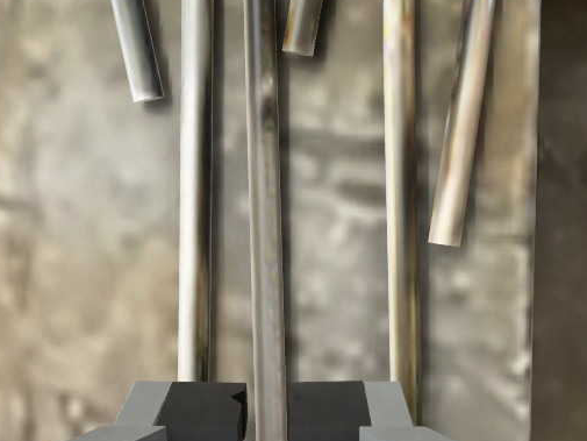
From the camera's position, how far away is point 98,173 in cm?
17.2

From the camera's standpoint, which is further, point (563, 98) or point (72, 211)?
point (563, 98)

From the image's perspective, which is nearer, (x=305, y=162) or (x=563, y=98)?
(x=305, y=162)

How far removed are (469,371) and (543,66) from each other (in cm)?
93.7

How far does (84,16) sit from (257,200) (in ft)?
0.167

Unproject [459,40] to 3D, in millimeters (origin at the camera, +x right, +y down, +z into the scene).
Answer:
(30, -33, 159)

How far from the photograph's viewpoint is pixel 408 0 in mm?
159

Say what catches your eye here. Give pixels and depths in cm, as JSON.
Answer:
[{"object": "long thin metal rod", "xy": [405, 332], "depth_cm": 15.7}]

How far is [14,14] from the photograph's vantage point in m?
0.173

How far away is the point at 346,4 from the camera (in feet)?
0.546

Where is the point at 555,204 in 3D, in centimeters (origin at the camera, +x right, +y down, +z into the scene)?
(31.3, -1.9, 104.1)

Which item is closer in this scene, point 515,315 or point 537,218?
point 515,315

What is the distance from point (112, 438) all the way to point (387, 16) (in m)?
0.095

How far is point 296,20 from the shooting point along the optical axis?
160 mm

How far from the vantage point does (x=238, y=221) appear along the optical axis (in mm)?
169

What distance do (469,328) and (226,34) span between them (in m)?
0.073

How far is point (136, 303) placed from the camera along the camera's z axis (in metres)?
0.171

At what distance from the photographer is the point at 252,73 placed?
0.527 ft
